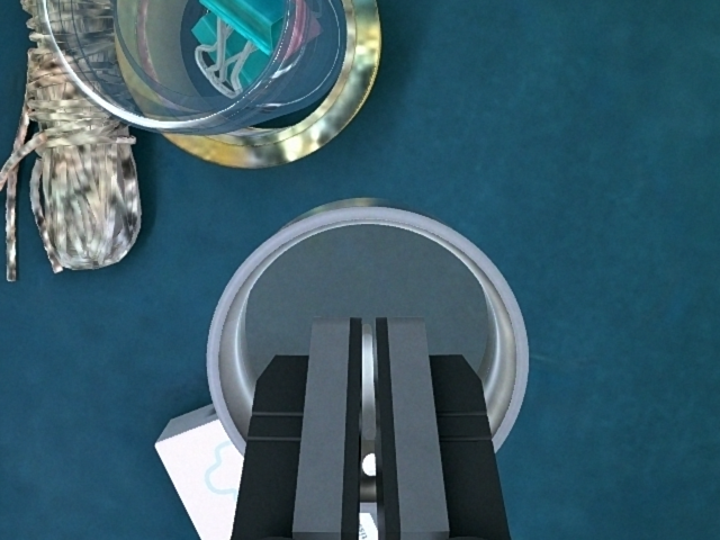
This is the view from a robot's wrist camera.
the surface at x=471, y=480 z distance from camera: 9.8 centimetres
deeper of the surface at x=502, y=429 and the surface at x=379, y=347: the surface at x=502, y=429
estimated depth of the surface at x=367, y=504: 13.9 centimetres
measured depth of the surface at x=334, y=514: 9.0 centimetres
